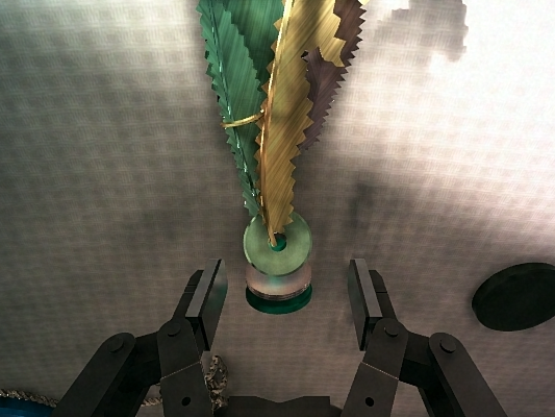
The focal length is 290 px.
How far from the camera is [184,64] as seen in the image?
0.419 ft

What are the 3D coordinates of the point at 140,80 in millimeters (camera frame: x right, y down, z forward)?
(-59, -55, 133)

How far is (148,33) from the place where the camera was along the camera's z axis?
0.123 metres

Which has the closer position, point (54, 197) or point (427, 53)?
point (427, 53)

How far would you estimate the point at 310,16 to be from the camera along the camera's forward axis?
4.01 inches

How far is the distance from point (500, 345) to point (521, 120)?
0.180 metres

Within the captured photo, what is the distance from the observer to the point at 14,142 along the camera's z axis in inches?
5.96

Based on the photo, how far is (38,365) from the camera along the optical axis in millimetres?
252

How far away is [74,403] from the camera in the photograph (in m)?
0.092

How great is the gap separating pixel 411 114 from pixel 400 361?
0.339 ft

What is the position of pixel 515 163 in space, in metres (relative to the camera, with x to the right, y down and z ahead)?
(0.121, -0.023, 0.140)

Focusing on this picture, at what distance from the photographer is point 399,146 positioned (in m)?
0.140

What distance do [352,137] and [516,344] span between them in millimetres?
217

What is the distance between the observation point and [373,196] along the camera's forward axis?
0.154 meters

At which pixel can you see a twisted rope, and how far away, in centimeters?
(10, 393), 26.9 centimeters

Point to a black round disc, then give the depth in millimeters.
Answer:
(531, 287), 173 millimeters

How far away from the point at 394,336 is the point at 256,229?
0.080 m

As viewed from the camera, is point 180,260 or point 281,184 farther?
point 180,260
